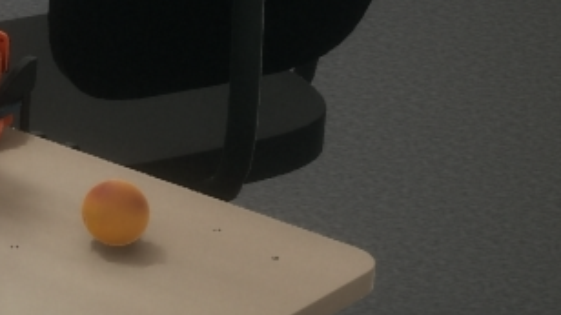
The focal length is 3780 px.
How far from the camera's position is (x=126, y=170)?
3.69 m

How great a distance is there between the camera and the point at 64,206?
3.59 metres

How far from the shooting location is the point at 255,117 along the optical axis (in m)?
4.33

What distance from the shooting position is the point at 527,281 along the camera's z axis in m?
5.31

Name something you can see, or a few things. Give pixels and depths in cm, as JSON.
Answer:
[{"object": "yellow peach", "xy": [128, 210], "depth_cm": 348.7}]

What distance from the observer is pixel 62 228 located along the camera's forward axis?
11.632ft

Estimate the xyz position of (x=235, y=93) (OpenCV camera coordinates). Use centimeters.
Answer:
(-5.1, -7.3, 431.7)

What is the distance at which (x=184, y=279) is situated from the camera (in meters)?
3.46

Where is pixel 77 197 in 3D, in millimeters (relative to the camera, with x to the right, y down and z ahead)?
(-194, 38, 3615)

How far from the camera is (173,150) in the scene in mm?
4408

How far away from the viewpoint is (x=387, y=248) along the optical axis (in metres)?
5.37
